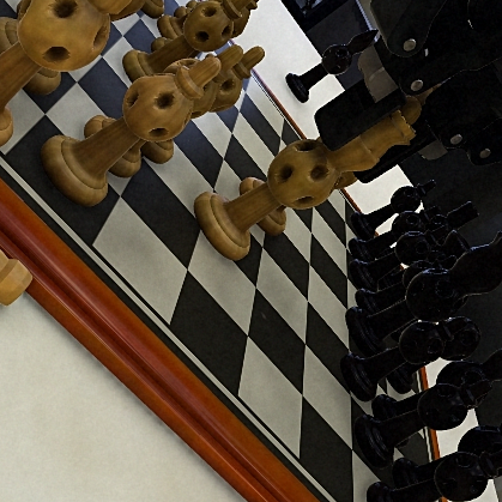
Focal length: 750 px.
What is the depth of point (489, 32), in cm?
27.6
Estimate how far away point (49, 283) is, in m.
0.234
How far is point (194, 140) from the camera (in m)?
0.384
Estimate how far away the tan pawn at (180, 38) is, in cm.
34.7
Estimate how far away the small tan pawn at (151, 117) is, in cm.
24.9
